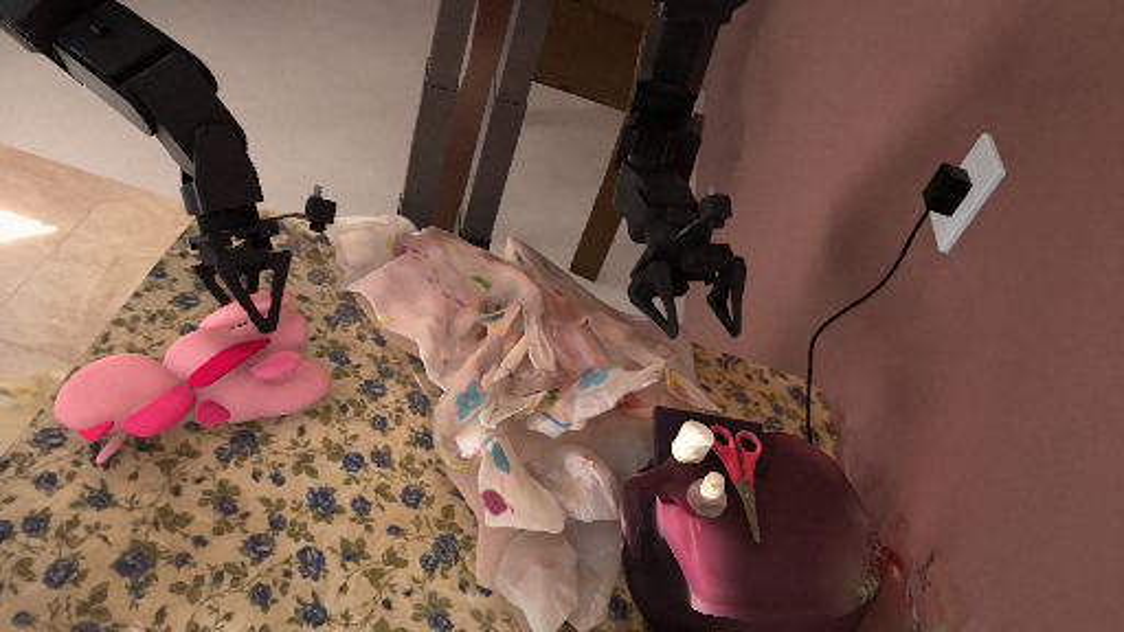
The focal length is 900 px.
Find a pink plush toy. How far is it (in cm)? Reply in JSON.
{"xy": [174, 385], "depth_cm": 83.1}
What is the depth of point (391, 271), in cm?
101.6
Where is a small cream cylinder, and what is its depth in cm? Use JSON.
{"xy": [683, 450], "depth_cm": 82.9}
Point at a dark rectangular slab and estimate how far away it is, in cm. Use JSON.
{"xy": [672, 418], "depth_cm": 88.5}
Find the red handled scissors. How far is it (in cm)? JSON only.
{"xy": [732, 459], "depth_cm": 84.7}
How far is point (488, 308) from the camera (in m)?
1.01
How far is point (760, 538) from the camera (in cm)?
80.8
